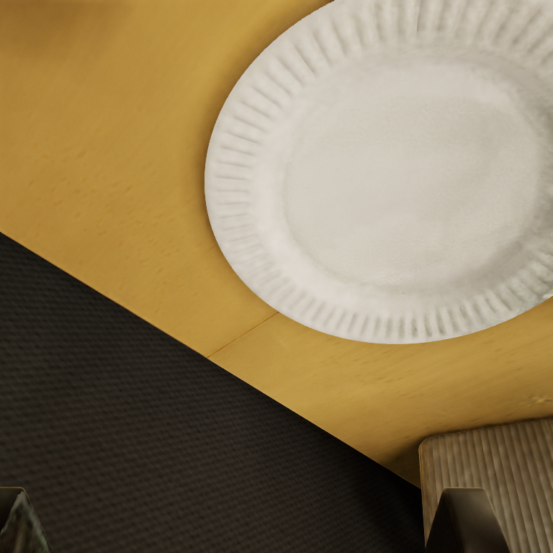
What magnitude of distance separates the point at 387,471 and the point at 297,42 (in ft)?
1.698

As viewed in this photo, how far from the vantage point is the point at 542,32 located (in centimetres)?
20.2

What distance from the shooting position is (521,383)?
1.258 ft

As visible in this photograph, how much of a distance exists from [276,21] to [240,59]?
0.024 m

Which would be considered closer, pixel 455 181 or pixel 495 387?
pixel 455 181

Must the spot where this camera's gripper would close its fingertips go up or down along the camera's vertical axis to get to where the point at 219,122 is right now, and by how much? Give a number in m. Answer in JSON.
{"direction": "up", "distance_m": 0.117}

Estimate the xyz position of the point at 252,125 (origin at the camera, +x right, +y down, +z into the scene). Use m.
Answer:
(-0.012, -0.076, 0.244)

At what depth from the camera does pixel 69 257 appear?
33.6 cm

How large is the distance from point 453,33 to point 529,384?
11.27 inches

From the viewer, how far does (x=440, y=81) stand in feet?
0.755

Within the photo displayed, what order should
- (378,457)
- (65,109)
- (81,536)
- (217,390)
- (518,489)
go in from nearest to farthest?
(65,109)
(81,536)
(518,489)
(217,390)
(378,457)

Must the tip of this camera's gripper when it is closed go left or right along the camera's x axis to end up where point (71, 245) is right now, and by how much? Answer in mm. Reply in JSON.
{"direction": "left", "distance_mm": 131}

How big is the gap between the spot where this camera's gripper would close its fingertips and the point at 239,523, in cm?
34.9

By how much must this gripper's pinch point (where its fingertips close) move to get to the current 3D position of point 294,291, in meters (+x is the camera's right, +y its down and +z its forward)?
(0.020, -0.030, 0.223)

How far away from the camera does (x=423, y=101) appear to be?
237 millimetres

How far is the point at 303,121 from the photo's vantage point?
0.250 meters

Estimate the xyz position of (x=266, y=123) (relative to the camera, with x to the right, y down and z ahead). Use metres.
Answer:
(-0.005, -0.077, 0.243)

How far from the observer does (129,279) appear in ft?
1.132

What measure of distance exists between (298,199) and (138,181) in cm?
9.5

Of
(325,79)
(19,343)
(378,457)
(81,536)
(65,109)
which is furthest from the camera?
(378,457)

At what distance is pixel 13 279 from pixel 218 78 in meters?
0.237

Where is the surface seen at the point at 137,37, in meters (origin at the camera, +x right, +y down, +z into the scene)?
(-0.066, -0.113, 0.230)

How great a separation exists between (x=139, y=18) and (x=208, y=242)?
0.439 feet

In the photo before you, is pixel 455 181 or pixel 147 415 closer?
pixel 455 181

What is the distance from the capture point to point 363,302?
1.073 feet

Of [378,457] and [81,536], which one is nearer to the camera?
[81,536]

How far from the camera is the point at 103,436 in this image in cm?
35.8
